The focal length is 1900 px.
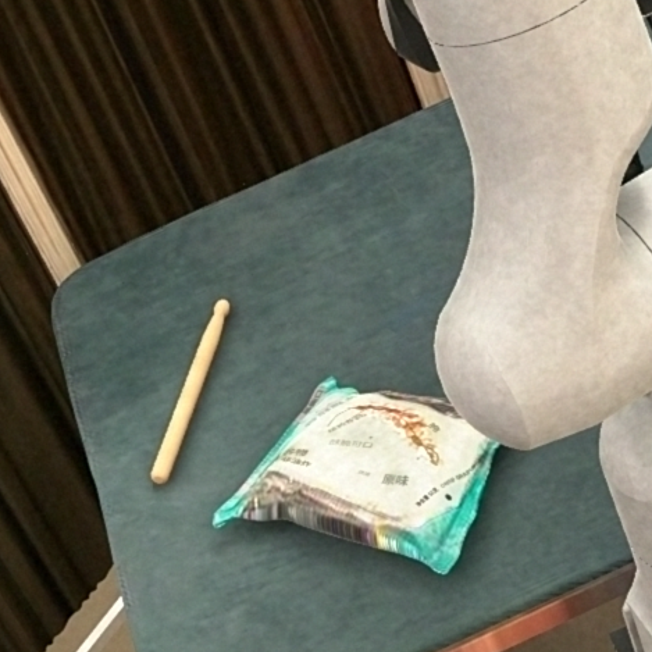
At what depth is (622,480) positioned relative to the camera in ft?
3.830

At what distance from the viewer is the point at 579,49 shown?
987 millimetres

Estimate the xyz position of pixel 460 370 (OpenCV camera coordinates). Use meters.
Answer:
(0.075, 0.025, 1.068)

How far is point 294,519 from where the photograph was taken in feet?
5.114

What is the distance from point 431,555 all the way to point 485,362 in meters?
0.444

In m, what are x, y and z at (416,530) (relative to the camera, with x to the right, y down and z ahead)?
(0.070, 0.159, 1.480)

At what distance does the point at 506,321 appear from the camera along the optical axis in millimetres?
1050

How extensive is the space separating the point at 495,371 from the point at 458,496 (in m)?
0.471

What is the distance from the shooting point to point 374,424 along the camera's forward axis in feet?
5.148

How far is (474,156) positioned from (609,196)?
0.079m

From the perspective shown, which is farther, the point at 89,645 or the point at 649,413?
the point at 89,645

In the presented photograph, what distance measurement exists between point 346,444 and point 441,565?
15.1 centimetres

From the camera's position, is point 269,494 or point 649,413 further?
point 269,494

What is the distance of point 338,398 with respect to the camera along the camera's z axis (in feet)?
5.335

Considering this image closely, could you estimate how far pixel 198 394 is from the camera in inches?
69.01

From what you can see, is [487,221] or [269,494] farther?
[269,494]

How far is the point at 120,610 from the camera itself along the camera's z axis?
93.66 inches
